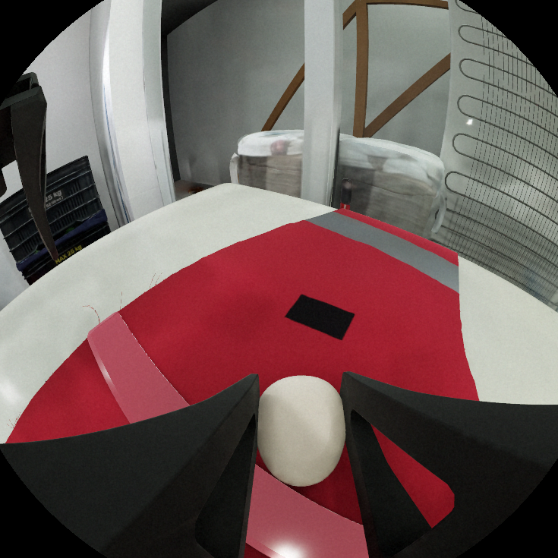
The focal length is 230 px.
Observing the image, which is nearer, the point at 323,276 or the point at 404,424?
the point at 404,424

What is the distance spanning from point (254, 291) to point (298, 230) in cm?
10.1

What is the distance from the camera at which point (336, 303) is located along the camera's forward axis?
0.157 metres

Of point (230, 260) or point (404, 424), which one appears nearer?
point (404, 424)

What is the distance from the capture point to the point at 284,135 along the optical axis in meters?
0.502

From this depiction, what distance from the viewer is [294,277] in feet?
0.589

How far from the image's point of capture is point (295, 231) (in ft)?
0.779

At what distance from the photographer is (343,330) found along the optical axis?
0.139 m

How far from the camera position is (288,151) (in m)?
0.496

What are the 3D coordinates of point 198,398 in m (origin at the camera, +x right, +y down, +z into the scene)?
(-0.043, 0.064, 0.104)

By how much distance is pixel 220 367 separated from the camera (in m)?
0.120

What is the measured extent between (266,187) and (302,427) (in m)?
0.632

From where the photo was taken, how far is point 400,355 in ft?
0.398

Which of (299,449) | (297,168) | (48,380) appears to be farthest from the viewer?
(297,168)

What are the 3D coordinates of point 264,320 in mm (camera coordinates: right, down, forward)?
(-9, 27, 147)

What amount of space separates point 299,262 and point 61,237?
3.846 ft

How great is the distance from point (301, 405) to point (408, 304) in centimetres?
12.8

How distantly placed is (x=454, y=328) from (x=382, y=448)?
10.6cm

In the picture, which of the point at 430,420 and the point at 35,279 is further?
the point at 35,279

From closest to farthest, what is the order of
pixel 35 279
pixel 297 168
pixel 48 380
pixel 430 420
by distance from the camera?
pixel 430 420 < pixel 48 380 < pixel 297 168 < pixel 35 279

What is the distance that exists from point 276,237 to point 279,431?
190mm

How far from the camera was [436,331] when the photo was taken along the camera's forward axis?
13.2cm

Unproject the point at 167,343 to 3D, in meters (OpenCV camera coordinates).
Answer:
(-0.072, 0.042, 0.131)
